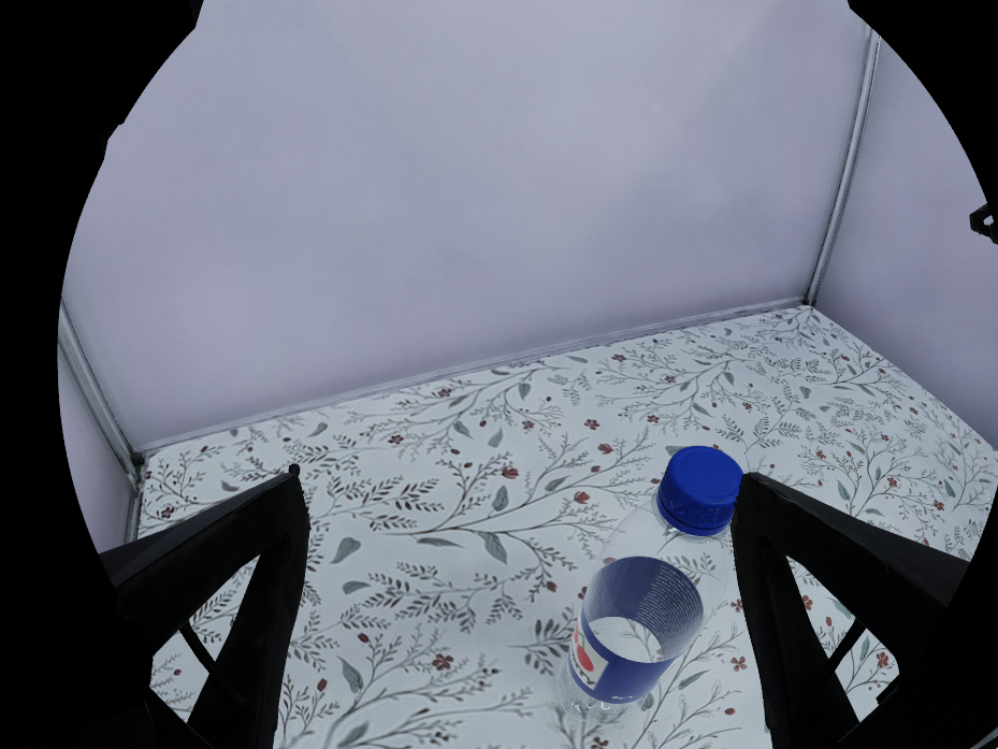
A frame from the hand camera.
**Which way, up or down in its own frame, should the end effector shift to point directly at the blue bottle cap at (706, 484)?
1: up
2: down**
2

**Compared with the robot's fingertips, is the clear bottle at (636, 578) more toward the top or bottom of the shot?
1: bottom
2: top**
1

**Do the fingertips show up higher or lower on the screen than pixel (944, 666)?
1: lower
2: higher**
2

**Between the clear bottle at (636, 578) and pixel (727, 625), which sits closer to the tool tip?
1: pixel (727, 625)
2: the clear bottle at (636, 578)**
2

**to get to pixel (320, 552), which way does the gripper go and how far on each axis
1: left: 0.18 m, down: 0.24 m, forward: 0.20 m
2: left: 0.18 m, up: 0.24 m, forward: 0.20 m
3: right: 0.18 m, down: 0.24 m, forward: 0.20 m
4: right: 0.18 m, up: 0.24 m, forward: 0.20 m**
1

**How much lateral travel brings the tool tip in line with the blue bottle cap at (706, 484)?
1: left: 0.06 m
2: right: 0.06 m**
2

